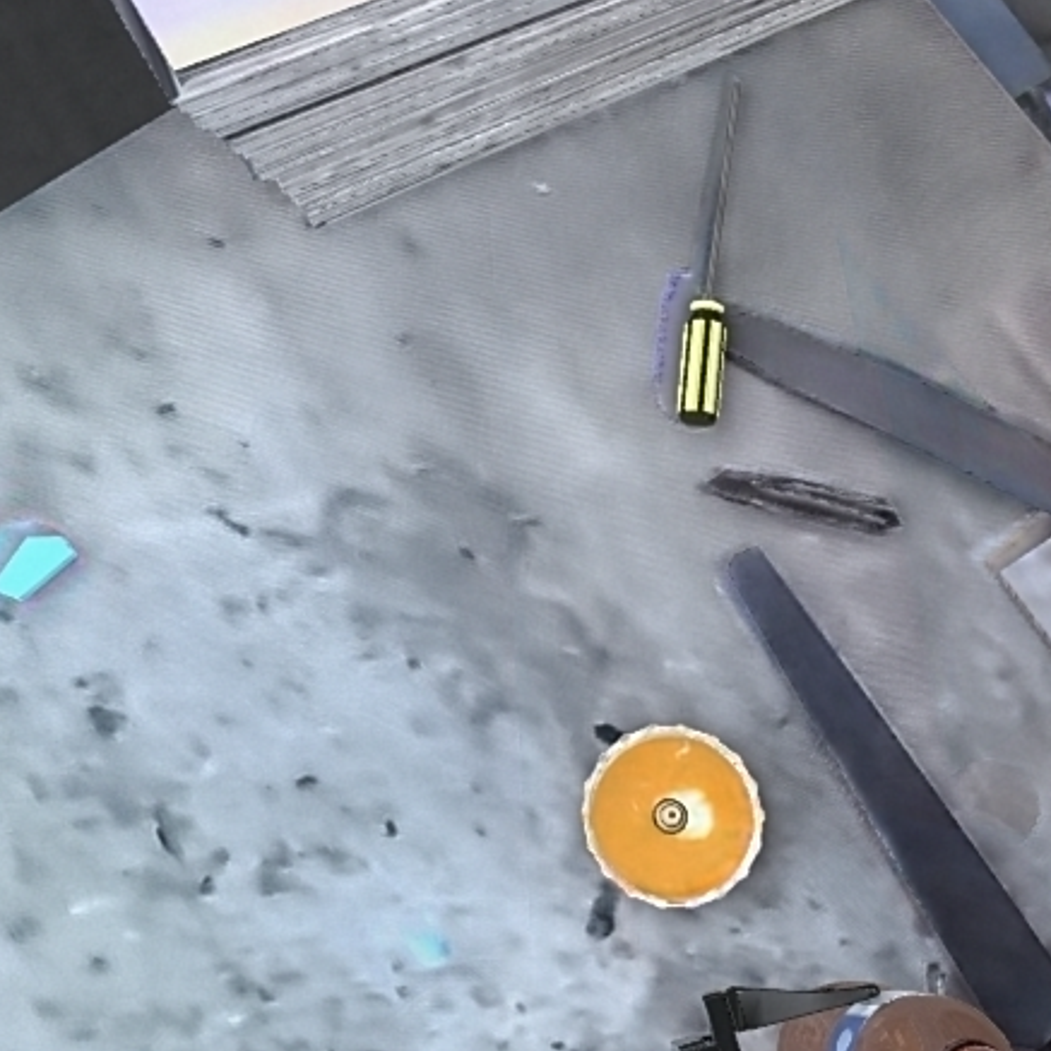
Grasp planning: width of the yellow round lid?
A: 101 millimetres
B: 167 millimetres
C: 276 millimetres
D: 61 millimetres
A
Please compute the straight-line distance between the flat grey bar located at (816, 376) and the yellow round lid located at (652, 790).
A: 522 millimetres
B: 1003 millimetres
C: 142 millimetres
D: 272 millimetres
D
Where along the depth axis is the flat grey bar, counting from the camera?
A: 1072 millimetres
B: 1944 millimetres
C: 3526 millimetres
A
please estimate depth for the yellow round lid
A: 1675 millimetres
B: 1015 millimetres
B
